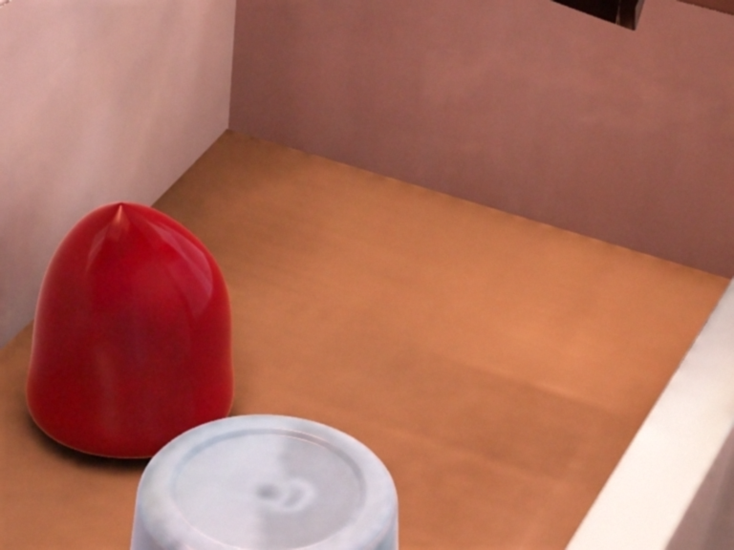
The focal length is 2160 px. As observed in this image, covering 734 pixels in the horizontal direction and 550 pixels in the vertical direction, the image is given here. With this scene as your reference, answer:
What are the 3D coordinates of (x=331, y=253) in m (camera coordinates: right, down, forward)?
(-0.008, -0.005, 0.490)

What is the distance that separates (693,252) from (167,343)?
0.447ft

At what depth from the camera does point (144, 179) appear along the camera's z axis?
0.49m

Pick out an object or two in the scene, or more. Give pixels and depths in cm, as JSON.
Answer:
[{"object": "red toy vegetable", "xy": [131, 352], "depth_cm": 41.3}]

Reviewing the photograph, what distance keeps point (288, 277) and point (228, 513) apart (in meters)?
0.17

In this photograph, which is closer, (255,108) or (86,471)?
(86,471)

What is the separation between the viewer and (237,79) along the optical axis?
52.1 centimetres

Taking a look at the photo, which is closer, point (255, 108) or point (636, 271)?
point (636, 271)

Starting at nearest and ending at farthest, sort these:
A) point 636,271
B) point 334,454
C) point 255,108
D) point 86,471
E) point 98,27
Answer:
point 334,454
point 86,471
point 98,27
point 636,271
point 255,108

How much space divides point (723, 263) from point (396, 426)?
94 mm

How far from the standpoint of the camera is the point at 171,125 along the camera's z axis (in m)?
0.50

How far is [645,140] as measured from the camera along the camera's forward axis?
482 mm

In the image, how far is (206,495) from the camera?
315mm

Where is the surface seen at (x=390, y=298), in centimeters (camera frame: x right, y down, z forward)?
(0.5, 0.5, 47.8)

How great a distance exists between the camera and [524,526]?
0.42m

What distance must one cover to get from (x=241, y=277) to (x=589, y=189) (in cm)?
8.2

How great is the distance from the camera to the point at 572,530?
16.48 inches

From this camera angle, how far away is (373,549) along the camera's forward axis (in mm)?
308
